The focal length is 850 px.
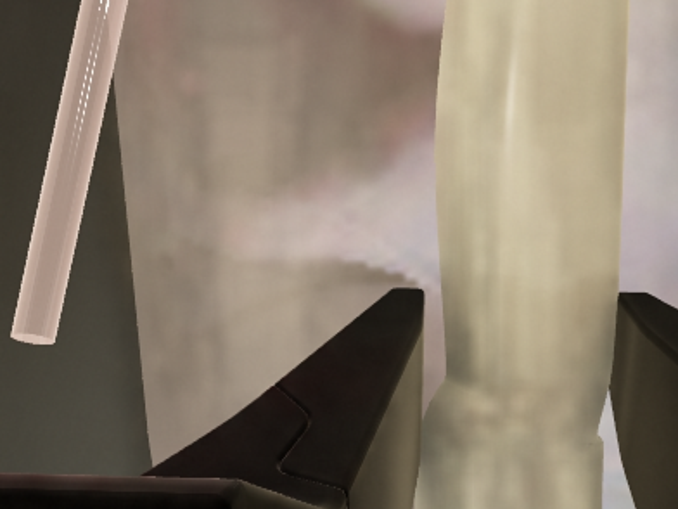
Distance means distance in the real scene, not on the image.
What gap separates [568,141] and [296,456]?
4.9 centimetres

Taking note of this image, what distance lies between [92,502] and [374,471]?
0.118 ft

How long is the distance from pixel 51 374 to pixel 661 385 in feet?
0.408

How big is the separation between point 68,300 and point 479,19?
117 mm

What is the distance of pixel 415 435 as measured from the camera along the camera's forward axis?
92 millimetres

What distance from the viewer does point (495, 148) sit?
0.292ft

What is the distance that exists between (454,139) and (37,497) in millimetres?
66

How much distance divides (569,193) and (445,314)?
0.020 meters

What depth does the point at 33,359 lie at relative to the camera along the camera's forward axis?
0.545 feet

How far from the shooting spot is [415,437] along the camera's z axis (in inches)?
3.64

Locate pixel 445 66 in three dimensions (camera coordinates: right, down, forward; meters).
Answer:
(0.012, -0.020, 0.093)

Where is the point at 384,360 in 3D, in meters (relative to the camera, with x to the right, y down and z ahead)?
(0.004, 0.010, 0.080)

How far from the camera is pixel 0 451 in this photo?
6.20 inches

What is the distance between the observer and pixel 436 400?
98 mm

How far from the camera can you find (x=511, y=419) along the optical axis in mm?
93

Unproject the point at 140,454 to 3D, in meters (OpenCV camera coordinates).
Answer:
(-0.044, 0.045, 0.192)

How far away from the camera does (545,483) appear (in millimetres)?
98

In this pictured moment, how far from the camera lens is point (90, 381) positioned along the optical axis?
0.181 m
